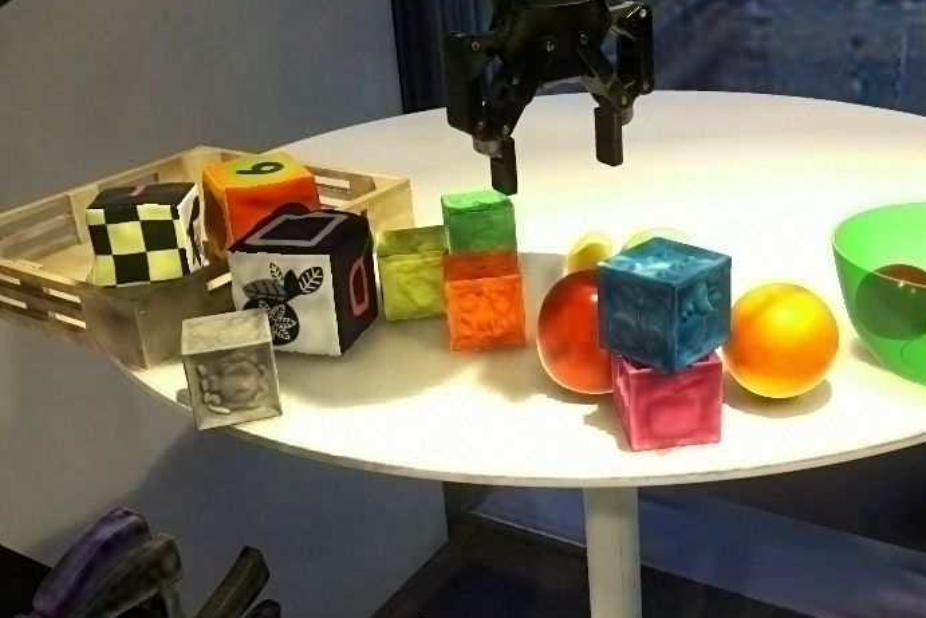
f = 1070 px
### How far do you reckon the yellow green cube at (405, 298) is from the gray cube at (245, 357)? No need to be exact.
roughly 7 in

### Width of the blue cube at (669, 286) please. No need to be exact.
roughly 3 in

### Could you figure out which of the orange cube at (481, 286) and the orange fruit at (803, 338) is farther away?
the orange cube

### Which is the far one, the gray cube at (245, 357) or the blue cube at (669, 286)?
the gray cube

### If you measured from the camera, would the yellow green cube at (405, 298) or the pink cube at (677, 412) be closer?
the pink cube

### What would you say the width of the orange cube at (481, 286) is? No need to be exact.
roughly 2 in

